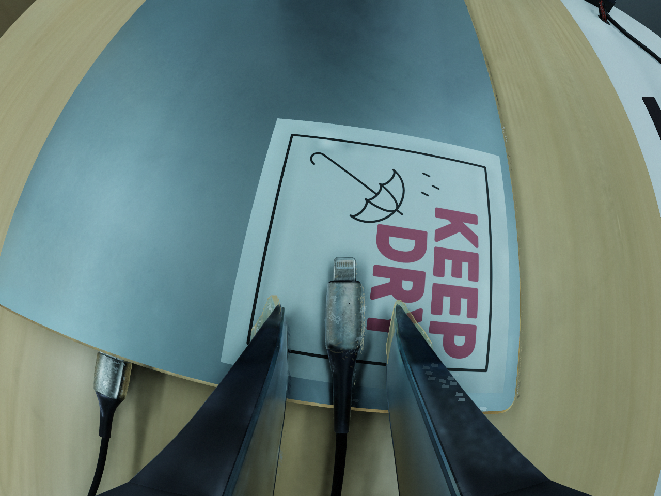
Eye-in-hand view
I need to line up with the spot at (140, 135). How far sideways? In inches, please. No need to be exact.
Left 3 inches.
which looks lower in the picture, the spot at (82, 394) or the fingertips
In the picture, the spot at (82, 394) appears lower than the fingertips.
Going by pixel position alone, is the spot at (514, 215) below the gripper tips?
Nope.
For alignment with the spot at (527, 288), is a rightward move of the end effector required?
Yep.
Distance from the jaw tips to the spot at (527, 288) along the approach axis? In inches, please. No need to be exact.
1 inch.
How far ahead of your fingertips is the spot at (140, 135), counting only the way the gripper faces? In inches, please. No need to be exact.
2 inches.
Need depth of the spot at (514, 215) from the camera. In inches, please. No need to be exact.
4 inches.
